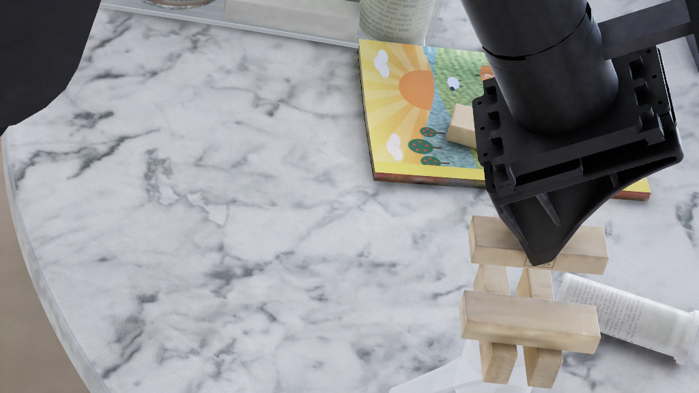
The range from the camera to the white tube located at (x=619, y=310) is 1066 mm.
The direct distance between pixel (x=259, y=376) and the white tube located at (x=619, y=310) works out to 226 mm.
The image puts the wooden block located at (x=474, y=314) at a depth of 951 mm.
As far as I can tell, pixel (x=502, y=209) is 906 mm from the camera.
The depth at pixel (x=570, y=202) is 929 mm.
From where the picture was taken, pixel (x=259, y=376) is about 1008 mm away.
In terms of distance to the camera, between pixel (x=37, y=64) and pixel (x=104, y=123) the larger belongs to pixel (x=104, y=123).
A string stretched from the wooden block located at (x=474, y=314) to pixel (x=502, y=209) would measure 74 mm.
